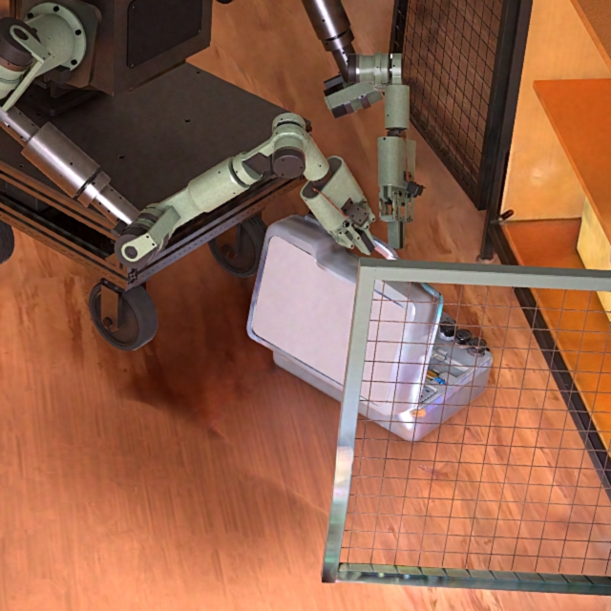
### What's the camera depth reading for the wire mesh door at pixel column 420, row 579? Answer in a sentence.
I'd estimate 3.49m.

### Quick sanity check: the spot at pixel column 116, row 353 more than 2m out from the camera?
Yes.

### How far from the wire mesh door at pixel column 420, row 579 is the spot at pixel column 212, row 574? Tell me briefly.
Roughly 0.40m in a straight line.

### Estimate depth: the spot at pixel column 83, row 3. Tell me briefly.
Approximately 3.79m.

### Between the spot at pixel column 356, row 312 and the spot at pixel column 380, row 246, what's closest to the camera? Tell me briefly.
Looks like the spot at pixel column 356, row 312.

